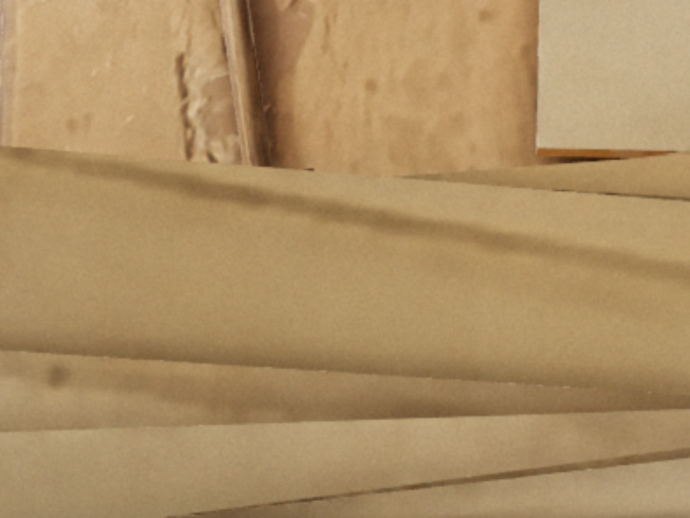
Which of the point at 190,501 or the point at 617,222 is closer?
the point at 190,501

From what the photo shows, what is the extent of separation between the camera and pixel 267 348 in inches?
13.88

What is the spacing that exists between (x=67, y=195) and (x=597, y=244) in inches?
6.11

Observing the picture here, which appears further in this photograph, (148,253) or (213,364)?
(148,253)

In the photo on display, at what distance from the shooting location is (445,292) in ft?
1.16

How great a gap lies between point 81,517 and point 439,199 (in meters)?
0.14

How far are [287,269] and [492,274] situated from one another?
58mm

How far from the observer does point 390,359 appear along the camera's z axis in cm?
34.8

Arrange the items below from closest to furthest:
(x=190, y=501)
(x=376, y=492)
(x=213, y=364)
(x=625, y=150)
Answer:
(x=376, y=492) → (x=190, y=501) → (x=213, y=364) → (x=625, y=150)

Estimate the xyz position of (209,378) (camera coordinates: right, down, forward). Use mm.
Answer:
(-37, 32, 340)

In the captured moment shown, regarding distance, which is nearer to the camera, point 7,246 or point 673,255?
point 673,255

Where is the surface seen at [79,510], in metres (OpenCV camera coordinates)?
(-0.064, 0.060, 0.300)

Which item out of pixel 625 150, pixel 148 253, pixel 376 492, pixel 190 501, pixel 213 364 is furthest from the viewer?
pixel 625 150

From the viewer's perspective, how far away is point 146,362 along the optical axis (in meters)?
0.34

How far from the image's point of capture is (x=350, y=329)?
352mm

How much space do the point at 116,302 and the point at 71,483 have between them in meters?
0.07

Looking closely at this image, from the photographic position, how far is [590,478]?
0.816 ft

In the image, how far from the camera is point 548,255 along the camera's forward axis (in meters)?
0.35

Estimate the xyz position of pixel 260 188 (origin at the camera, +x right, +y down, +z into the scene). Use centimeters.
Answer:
(-2.5, -2.1, 37.0)

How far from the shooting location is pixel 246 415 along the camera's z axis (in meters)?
0.34

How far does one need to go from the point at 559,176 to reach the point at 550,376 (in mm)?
71

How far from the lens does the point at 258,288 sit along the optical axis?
35.9cm

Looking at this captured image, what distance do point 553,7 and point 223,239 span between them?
1.149 feet
